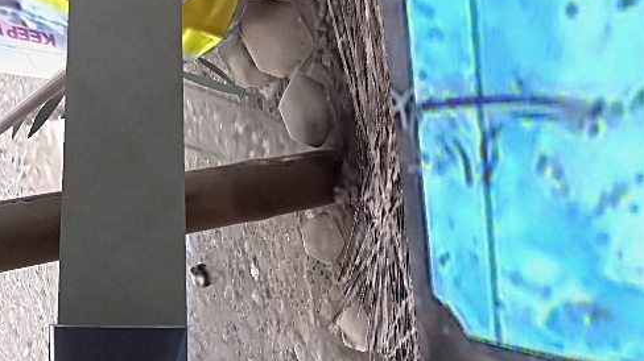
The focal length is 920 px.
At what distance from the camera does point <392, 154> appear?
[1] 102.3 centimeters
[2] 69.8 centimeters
1
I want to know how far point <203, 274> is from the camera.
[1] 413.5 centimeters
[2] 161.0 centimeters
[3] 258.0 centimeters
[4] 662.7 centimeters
2
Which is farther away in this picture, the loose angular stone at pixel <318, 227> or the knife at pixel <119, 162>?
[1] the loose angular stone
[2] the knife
1
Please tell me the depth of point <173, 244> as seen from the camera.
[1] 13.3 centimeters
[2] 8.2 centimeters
1
